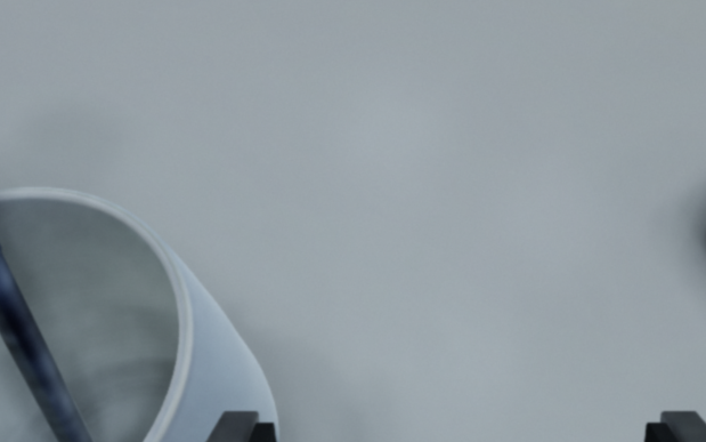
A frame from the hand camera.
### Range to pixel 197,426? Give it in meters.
0.15m

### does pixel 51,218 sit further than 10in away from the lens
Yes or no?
no

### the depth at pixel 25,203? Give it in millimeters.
178mm

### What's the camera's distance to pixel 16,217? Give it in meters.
0.18m

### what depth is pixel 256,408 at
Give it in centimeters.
19cm

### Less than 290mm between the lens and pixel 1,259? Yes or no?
yes

